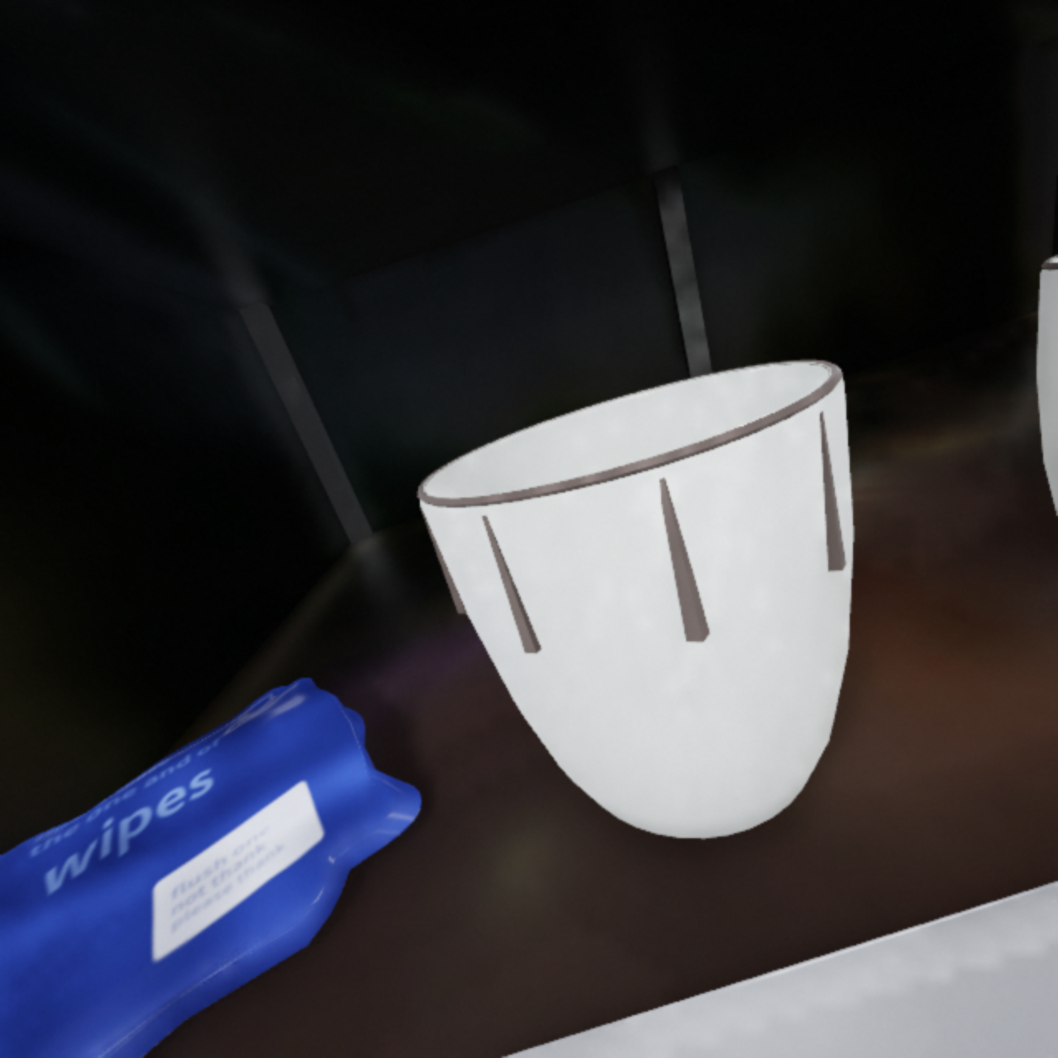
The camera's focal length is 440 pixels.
Input: wondering how long the white cup at pixel <693, 559> is
(Unit: cm) Leave out the unit.
Output: 10.2
Input: the white cup at pixel <693, 559> broader than 10cm
Output: No
Input: The white cup at pixel <693, 559> is how far from the camera? (Unit: cm) Leave out the unit.
Output: 5.6
